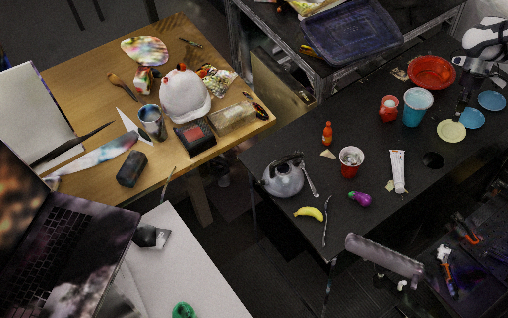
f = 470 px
Can the hand, opened 0.05 meters, get around the red cup at (350, 172)? Nope
Can the hand, opened 0.07 meters, get around the red bowl? Nope
Can the hand, opened 0.2 meters, get around the pale yellow saucer at (443, 131)? Yep
I need to know which of the multicolored box at (143, 77) and the red cup at (350, 172) is farther from the camera. The multicolored box
Could you estimate how far the pale yellow saucer at (443, 131) is from the camera (metres)? 1.65 meters
What's the distance to the dark blue rectangular tray at (338, 31) from the camera position (metres)? 1.83 meters
